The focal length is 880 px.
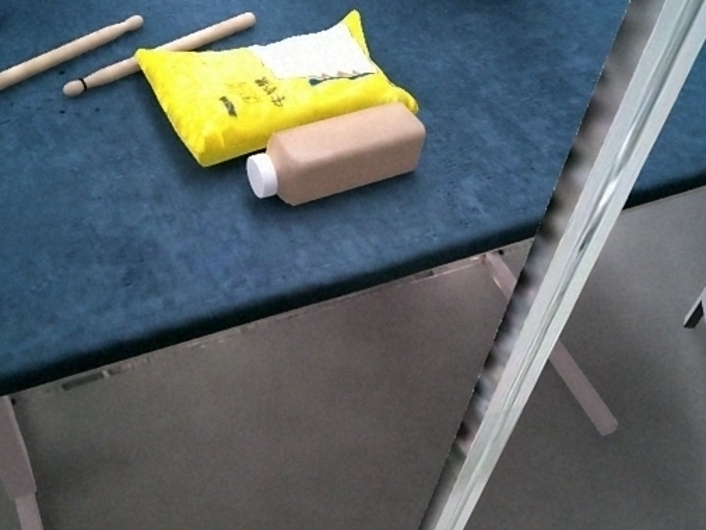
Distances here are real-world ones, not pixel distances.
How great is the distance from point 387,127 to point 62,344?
1.148 ft

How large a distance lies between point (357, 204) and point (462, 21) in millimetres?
342

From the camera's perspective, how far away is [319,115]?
84.3cm

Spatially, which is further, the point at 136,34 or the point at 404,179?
the point at 136,34

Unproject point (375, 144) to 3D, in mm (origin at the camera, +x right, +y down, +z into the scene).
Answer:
(20, -110, 806)

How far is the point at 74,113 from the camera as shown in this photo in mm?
865

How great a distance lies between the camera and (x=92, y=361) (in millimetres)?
698

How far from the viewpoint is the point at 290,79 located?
0.85m

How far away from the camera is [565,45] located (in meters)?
1.04

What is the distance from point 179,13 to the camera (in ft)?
3.26

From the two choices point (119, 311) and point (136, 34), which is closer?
point (119, 311)

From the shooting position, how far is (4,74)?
869 millimetres

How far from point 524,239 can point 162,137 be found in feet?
1.21

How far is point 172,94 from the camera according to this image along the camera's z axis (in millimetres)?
832

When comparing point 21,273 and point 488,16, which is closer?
point 21,273

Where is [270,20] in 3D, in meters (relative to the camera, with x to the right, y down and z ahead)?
(-0.094, -0.279, 1.004)

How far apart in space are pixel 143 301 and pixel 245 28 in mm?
400

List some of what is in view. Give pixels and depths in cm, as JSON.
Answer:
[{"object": "beige drink bottle", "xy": [334, 146], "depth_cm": 79.4}, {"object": "wooden drumstick", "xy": [196, 39], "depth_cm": 94.5}]
